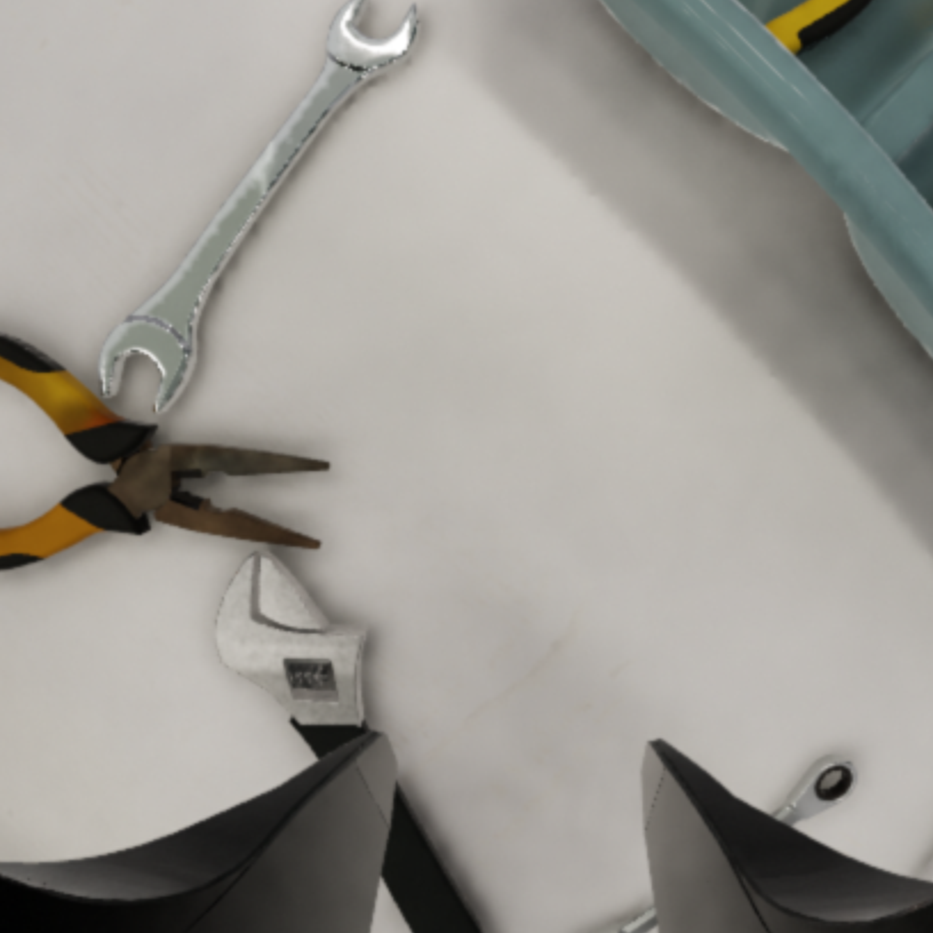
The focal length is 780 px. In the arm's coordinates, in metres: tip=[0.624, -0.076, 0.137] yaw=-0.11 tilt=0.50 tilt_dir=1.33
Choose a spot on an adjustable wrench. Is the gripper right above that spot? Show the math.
Adjustable wrench: at (252, 609)
Where the gripper would land: (503, 567)
Error right in the image ≈ -0.082 m
Error up in the image ≈ -0.012 m
Image right, in the arm's axes = (cos(yaw), sin(yaw)) = (cos(-0.11), sin(-0.11)) = (0.994, -0.110)
Image up, in the arm's axes = (-sin(yaw), cos(yaw)) = (0.110, 0.994)
Move = error right * image right + error up * image up = -0.082 * (0.994, -0.110) + (-0.012) * (0.110, 0.994) = (-0.083, -0.003) m
Target = tip + move = (0.624, -0.076) + (-0.083, -0.003) = (0.541, -0.079) m
Distance to move = sqrt((-0.083)^2 + (-0.003)^2) = 0.083 m
Lined up (within 0.02 m)? 0.083 >= 0.02, so no
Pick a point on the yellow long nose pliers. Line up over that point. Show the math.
Yellow long nose pliers: at (72, 405)
Where the gripper would land: (503, 567)
Error right in the image ≈ -0.141 m
Error up in the image ≈ 0.056 m
Image right, in the arm's axes = (cos(yaw), sin(yaw)) = (cos(-0.11), sin(-0.11)) = (0.994, -0.110)
Image up, in the arm's axes = (-sin(yaw), cos(yaw)) = (0.110, 0.994)
Move = error right * image right + error up * image up = -0.141 * (0.994, -0.110) + 0.056 * (0.110, 0.994) = (-0.134, 0.071) m
Target = tip + move = (0.624, -0.076) + (-0.134, 0.071) = (0.490, -0.005) m
Distance to move = sqrt((-0.134)^2 + 0.071^2) = 0.152 m
Lined up before moving (within 0.02 m)? 0.152 >= 0.02, so no
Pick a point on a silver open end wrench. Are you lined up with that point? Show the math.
Silver open end wrench: at (184, 300)
Where the gripper would land: (503, 567)
Error right in the image ≈ -0.102 m
Error up in the image ≈ 0.087 m
Image right, in the arm's axes = (cos(yaw), sin(yaw)) = (cos(-0.11), sin(-0.11)) = (0.994, -0.110)
Image up, in the arm's axes = (-sin(yaw), cos(yaw)) = (0.110, 0.994)
Move = error right * image right + error up * image up = -0.102 * (0.994, -0.110) + 0.087 * (0.110, 0.994) = (-0.092, 0.098) m
Target = tip + move = (0.624, -0.076) + (-0.092, 0.098) = (0.532, 0.022) m
Distance to move = sqrt((-0.092)^2 + 0.098^2) = 0.134 m
Lined up (within 0.02 m)? 0.134 >= 0.02, so no
